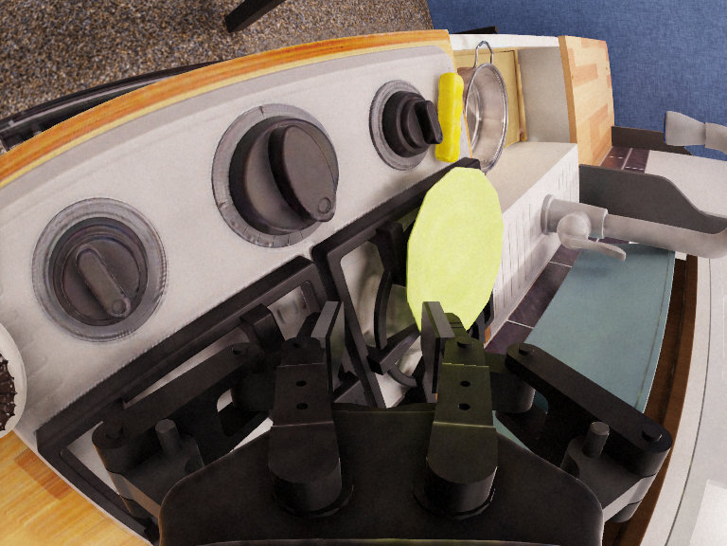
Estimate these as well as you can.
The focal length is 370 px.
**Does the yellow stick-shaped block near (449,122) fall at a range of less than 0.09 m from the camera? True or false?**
false

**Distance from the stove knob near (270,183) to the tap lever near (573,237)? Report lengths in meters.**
roughly 0.326 m

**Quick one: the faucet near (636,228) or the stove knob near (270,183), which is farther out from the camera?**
the faucet

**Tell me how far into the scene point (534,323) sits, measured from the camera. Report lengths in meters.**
roughly 0.347 m

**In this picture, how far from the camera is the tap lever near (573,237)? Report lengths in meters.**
roughly 0.339 m

